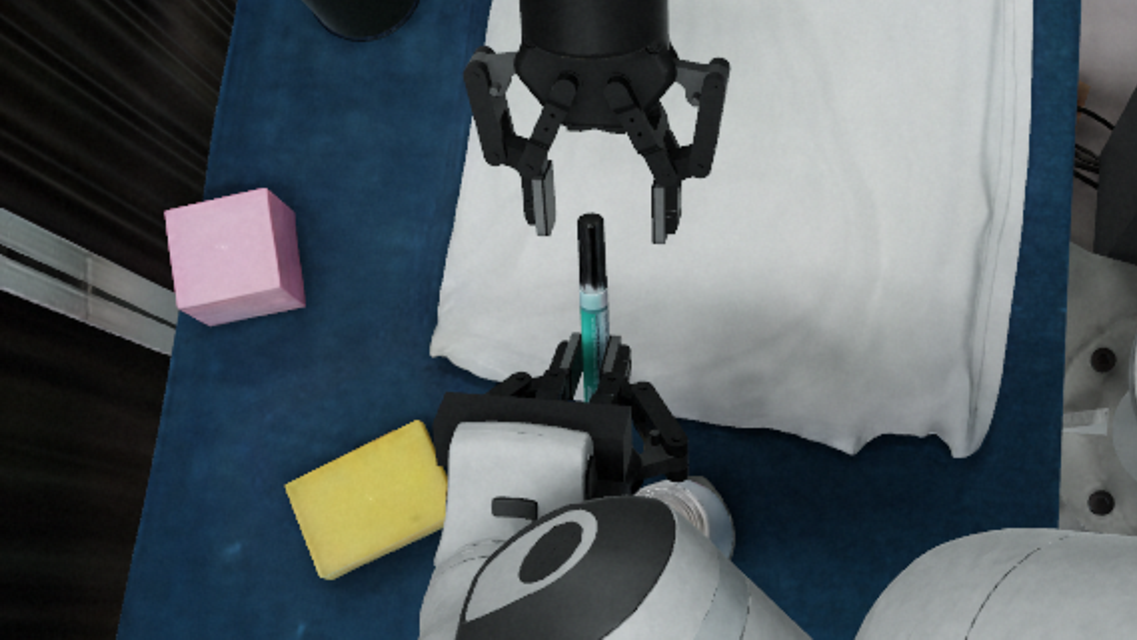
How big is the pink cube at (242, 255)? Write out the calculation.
True size ≈ 8.9 cm
Edge pixels: (172, 266), (297, 248)
Apparent size = √((297 - 172)² + (266 - 248)²) = 126 px
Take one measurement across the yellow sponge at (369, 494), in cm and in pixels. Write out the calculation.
True size ≈ 6.9 cm
Edge pixels: (349, 454), (396, 549)
Apparent size = √((396 - 349)² + (549 - 454)²) = 106 px
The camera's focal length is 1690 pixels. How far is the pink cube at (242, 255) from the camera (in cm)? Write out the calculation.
Distance from the camera = focal length · true size / apparent size = 1690 · 8.9 / 126 = 119.4 cm
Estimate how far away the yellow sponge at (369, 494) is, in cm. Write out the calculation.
Distance from the camera = focal length · true size / apparent size = 1690 · 6.9 / 106 = 110.0 cm
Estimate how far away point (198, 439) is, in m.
1.148
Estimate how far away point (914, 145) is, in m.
1.138
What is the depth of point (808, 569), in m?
1.082
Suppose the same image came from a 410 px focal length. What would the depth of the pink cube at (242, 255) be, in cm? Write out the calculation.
Distance from the camera = focal length · true size / apparent size = 410 · 8.9 / 126 = 29.0 cm
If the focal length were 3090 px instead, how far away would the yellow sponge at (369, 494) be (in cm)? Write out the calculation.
Distance from the camera = focal length · true size / apparent size = 3090 · 6.9 / 106 = 201.1 cm
